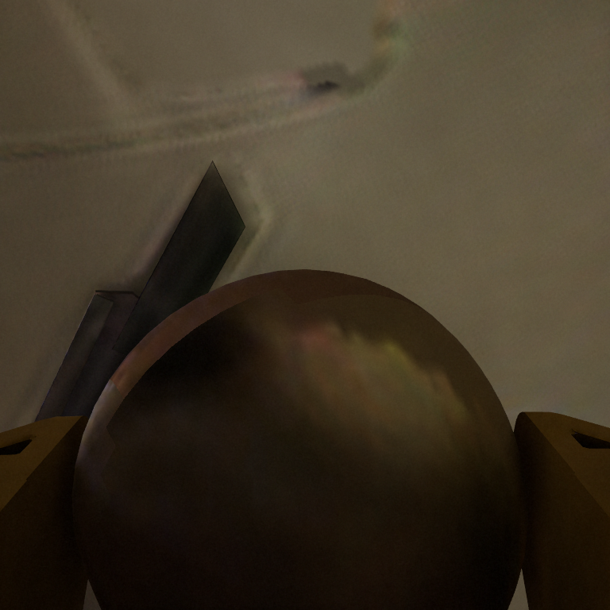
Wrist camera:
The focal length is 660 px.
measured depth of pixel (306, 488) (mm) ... 68
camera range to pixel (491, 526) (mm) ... 77
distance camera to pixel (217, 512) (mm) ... 67
